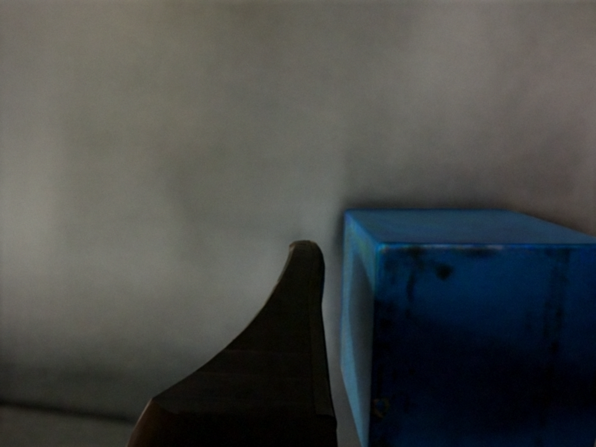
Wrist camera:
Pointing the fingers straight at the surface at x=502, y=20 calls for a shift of 19 mm to the right and 54 mm up.
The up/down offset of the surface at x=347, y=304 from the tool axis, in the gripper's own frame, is 15 mm down.
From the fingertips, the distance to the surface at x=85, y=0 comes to 121 mm.
